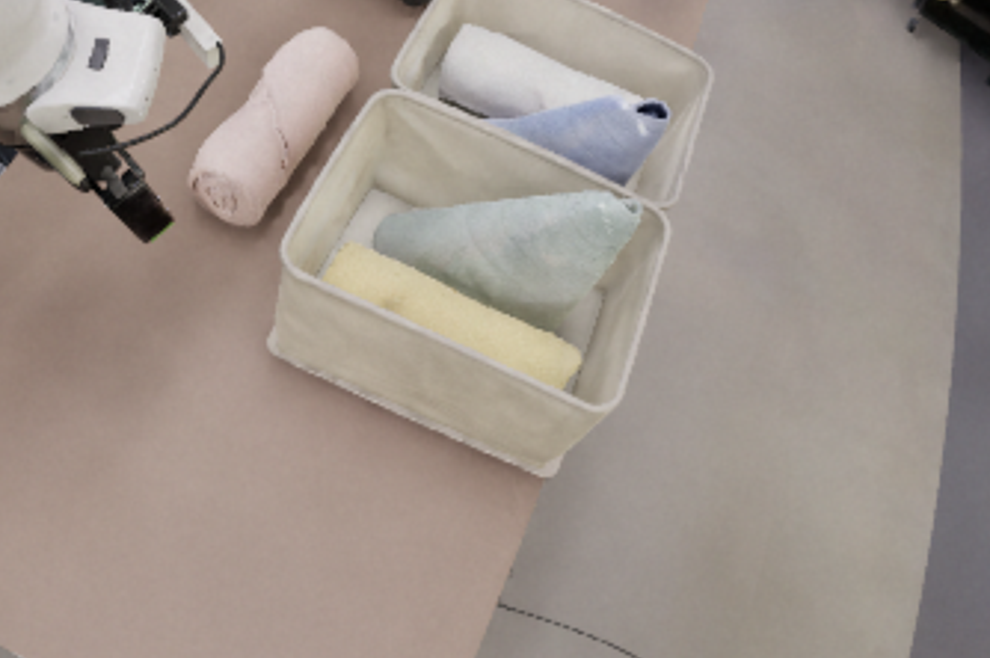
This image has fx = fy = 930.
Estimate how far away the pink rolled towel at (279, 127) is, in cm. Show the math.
Physical size ≈ 7.3 cm
Opposite edges: (246, 103), (308, 148)
Size in pixels = √((308 − 246)² + (148 − 103)²) = 77 px
Distance from the camera = focal length × physical size ÷ size in pixels = 930 × 7.3 ÷ 77 = 88.2 cm
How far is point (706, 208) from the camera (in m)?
2.159
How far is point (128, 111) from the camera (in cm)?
48.7
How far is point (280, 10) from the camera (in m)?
1.002
